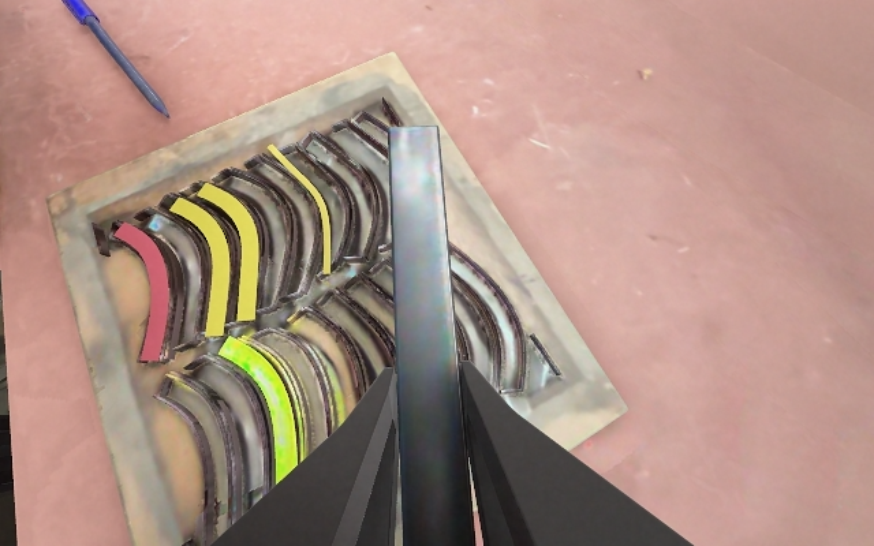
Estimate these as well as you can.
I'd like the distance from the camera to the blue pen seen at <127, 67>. Approximately 25.5 centimetres.
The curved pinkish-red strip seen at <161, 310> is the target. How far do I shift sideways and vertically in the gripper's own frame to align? Left by 13.3 centimetres and down by 2.2 centimetres.
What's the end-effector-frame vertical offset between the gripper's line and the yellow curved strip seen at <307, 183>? Up by 3.0 centimetres.
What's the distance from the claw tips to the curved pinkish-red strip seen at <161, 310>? Approximately 15.7 centimetres.
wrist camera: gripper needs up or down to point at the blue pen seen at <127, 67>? Up.
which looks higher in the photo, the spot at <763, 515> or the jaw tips The jaw tips.
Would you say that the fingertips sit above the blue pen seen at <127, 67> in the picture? No.
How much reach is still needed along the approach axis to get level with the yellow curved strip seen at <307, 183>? Approximately 12.7 centimetres.
